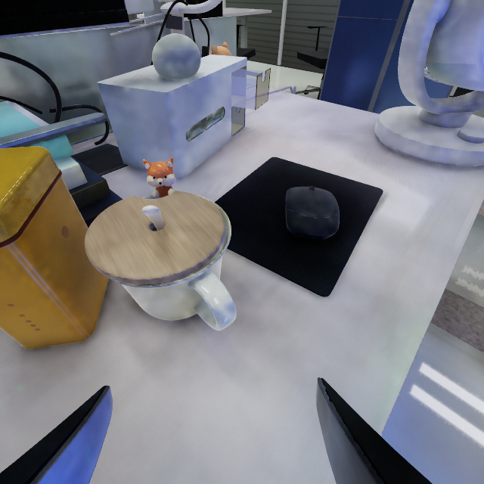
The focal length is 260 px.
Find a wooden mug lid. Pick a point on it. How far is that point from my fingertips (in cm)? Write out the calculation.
Where the fingertips would meet: pixel (214, 394), depth: about 9.6 cm
Wooden mug lid: pixel (166, 251), depth: about 17.7 cm
Forward = object depth - fingertip depth = 17.7 - 9.6 = 8.1 cm
Right of the fingertips: about -3.8 cm
Down from the fingertips: about -5.0 cm
Straight-line distance = sqrt(forward^2 + right^2 + down^2) = sqrt(8.1^2 + (-3.8)^2 + (-5.0)^2) = 10.2 cm
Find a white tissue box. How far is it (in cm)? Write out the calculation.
Position in the image: (202, 128)
Opposite edges: (115, 138), (269, 90)
Size in pixels = sqrt((269 - 115)^2 + (138 - 90)^2) = 161 px
Physical size: about 26.8 cm
Distance = focal length * physical size / size in pixels = 260 * 26.8 / 161 = 43.3 cm
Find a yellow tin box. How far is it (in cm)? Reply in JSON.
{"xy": [66, 302], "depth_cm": 18.5}
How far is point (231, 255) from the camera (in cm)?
28.2
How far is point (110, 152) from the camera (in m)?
0.454
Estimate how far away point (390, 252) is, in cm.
28.4
